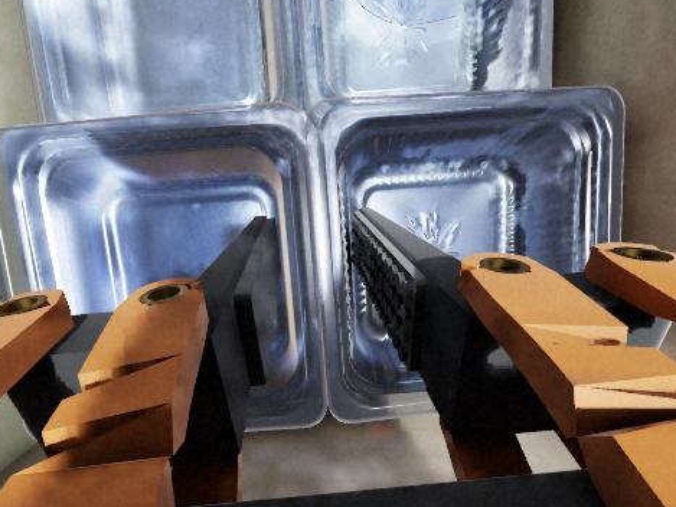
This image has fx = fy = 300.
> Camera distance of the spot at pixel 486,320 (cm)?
3.5cm.
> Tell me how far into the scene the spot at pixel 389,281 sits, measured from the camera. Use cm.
6.7cm.
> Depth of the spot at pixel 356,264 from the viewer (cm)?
10.4cm.
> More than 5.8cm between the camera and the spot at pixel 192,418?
No.
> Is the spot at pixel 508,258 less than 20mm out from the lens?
No.
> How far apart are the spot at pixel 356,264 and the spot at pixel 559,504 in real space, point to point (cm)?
8.7cm.
